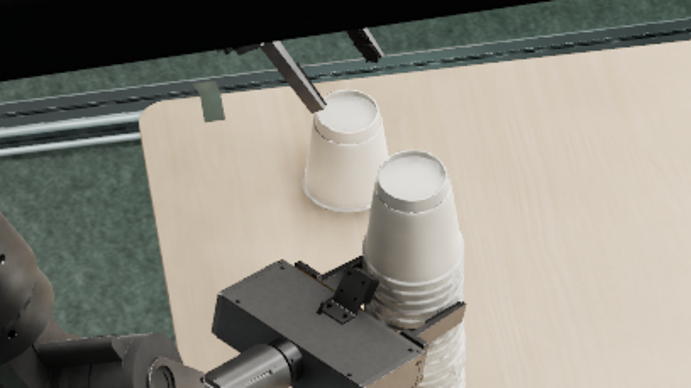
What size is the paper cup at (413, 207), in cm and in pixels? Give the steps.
Physical span ≈ 11.6 cm
Endpoints: (413, 150), (413, 285)
Span in the image = 285 − 150 = 135 px
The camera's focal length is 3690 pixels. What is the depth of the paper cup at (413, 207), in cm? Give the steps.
Distance = focal length × physical span ÷ span in the image = 3690 × 11.6 ÷ 135 = 317.1 cm
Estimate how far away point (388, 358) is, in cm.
308.4
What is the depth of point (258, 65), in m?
4.700
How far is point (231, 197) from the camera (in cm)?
351.2
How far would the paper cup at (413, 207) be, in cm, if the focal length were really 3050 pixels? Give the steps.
Distance = focal length × physical span ÷ span in the image = 3050 × 11.6 ÷ 135 = 262.1 cm
